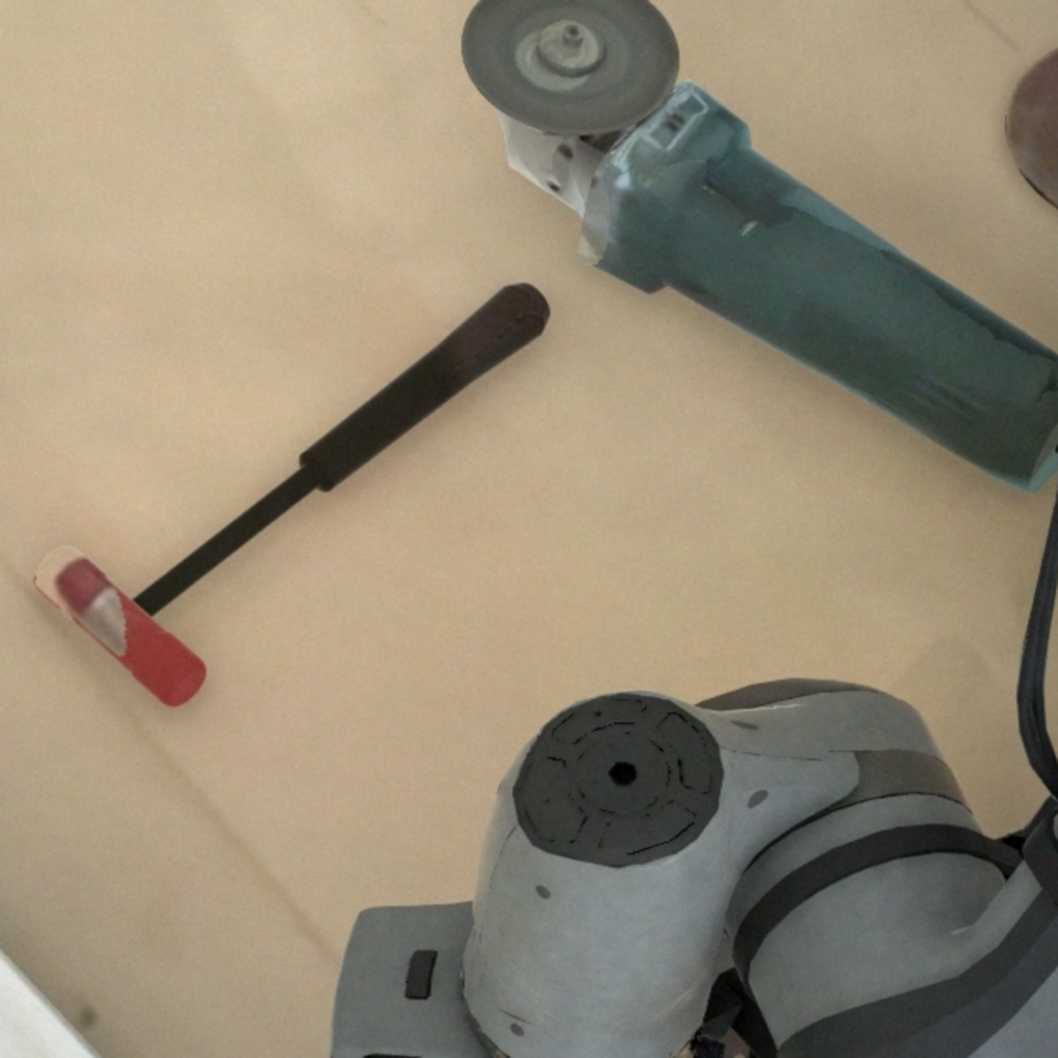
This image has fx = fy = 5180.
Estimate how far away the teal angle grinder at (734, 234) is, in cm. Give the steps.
Actual size: about 34.8 cm
Opposite edges: (473, 10), (1033, 492)
Apparent size = sqrt((1033 - 473)^2 + (492 - 10)^2) = 739 px
Depth = focal length * actual size / apparent size = 5180 * 34.8 / 739 = 243.9 cm
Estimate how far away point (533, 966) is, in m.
1.77
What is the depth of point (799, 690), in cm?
181.0
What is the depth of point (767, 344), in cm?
242.5
